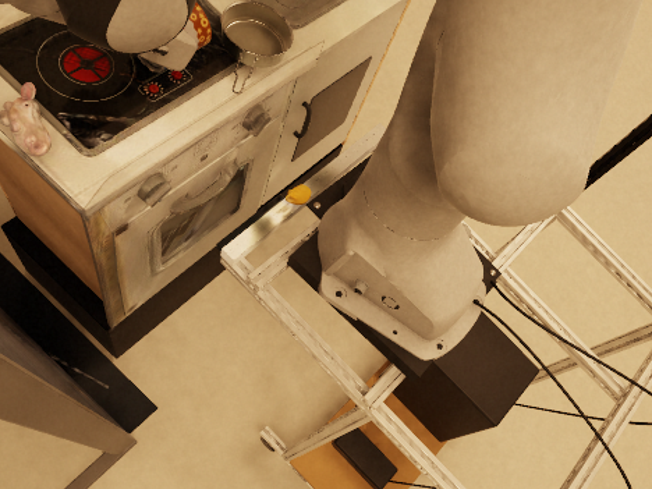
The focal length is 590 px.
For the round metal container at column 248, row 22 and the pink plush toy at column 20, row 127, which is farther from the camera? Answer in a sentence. It's the round metal container.
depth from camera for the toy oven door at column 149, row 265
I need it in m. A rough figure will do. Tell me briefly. Approximately 0.99 m.
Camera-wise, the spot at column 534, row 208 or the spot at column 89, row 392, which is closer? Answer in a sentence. The spot at column 534, row 208 is nearer the lens.
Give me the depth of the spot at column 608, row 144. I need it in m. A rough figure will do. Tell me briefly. Close to 1.92 m.
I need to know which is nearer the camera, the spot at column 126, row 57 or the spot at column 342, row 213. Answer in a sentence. The spot at column 342, row 213 is the nearer one.
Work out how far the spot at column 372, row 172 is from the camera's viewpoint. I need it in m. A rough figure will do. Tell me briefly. 0.55 m, roughly.
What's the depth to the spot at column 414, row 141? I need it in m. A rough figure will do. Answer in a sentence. It's about 0.49 m away.
